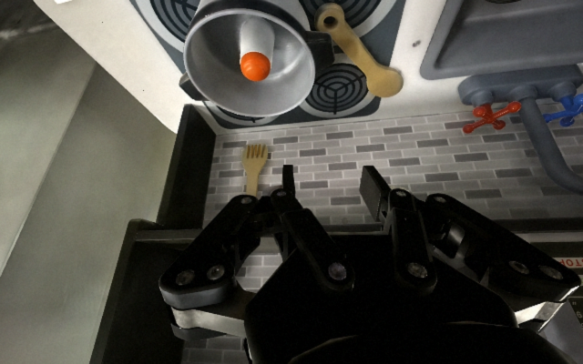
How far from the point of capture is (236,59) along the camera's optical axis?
0.282 m

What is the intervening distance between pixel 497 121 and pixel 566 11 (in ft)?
0.517

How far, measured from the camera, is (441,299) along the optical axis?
0.073 meters

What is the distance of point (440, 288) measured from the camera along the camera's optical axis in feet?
0.252

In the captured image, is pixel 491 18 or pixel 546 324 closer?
pixel 546 324

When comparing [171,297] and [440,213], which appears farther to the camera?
[440,213]

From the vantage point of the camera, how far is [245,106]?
28.9cm

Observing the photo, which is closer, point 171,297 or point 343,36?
point 171,297

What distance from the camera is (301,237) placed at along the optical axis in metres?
0.087

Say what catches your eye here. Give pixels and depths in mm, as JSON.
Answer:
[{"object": "faucet", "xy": [557, 166], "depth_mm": 254}, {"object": "blue cross tap handle", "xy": [572, 110], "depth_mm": 277}, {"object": "wooden utensil", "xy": [250, 160], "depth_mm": 387}, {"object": "red cross tap handle", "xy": [483, 111], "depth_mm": 279}, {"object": "wooden spoon", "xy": [390, 84], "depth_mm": 311}]

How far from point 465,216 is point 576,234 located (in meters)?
0.160

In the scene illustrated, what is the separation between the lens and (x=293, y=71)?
0.288m

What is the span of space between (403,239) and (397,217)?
14mm

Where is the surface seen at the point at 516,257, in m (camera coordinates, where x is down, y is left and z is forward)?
(0.027, -0.080, 0.085)

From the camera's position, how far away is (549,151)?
26.1 centimetres

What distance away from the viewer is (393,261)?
82mm

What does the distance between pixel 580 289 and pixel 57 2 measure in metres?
0.492

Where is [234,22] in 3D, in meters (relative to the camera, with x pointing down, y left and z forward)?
(-0.162, 0.058, 0.242)
